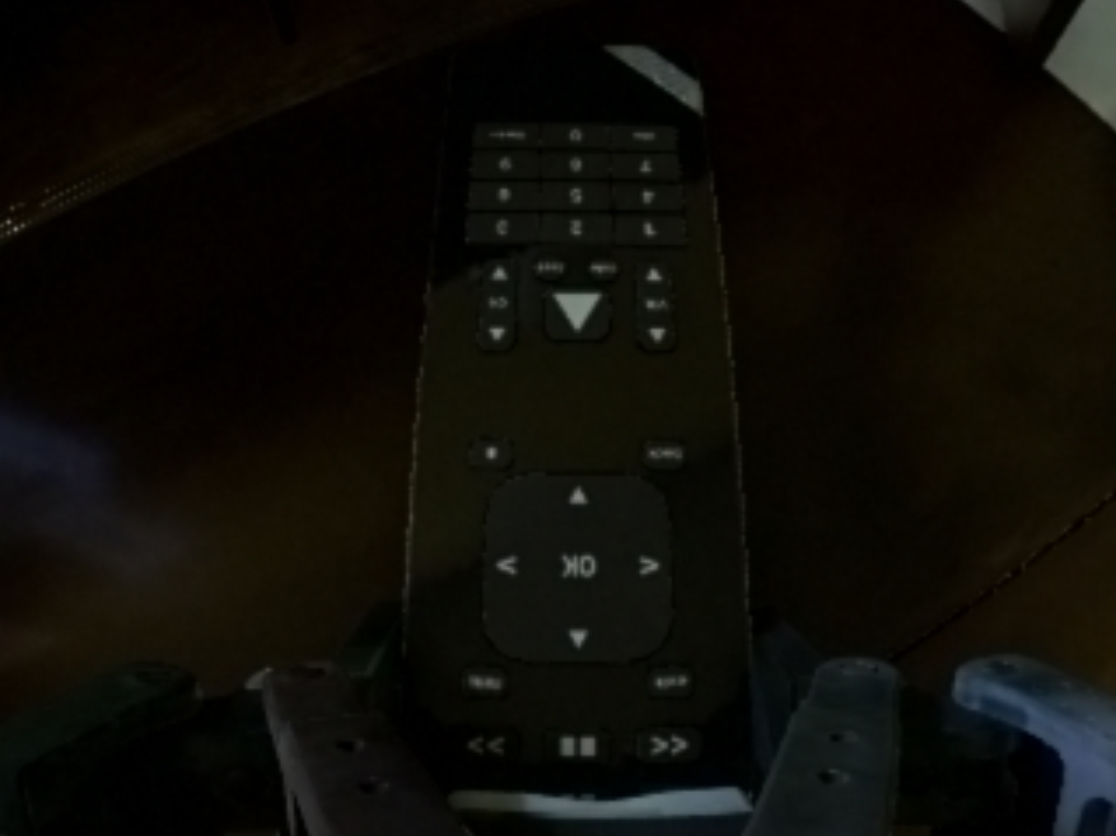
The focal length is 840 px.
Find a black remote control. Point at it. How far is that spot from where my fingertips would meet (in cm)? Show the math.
Where the fingertips would meet: pixel (573, 650), depth ~ 14.9 cm
Black remote control: pixel (613, 348), depth ~ 14.9 cm
Forward = object depth - fingertip depth = 14.9 - 14.9 = 0.0 cm
Right of the fingertips ~ 0.7 cm
Down from the fingertips ~ -5.6 cm
Distance = sqrt(forward**2 + right**2 + down**2) = sqrt(0.0**2 + 0.7**2 + (-5.6)**2) = 5.6 cm
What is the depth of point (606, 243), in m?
0.158
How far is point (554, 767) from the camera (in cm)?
11.8
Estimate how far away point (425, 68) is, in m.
0.254
